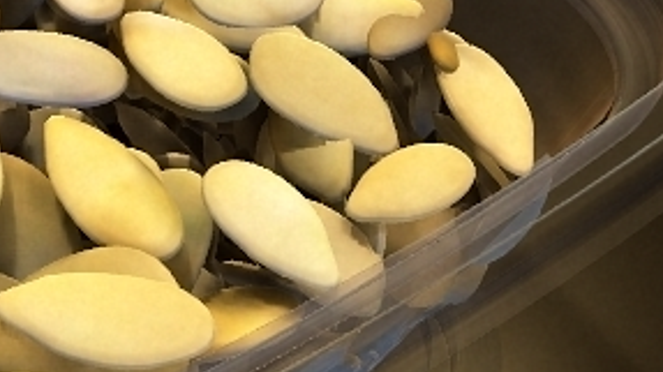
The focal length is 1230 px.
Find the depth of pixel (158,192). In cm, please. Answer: about 12.1 cm
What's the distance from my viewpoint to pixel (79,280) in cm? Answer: about 11.1 cm
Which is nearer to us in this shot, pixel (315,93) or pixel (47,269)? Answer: pixel (47,269)
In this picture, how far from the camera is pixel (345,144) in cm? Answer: about 13.4 cm
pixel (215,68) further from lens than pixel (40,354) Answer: yes
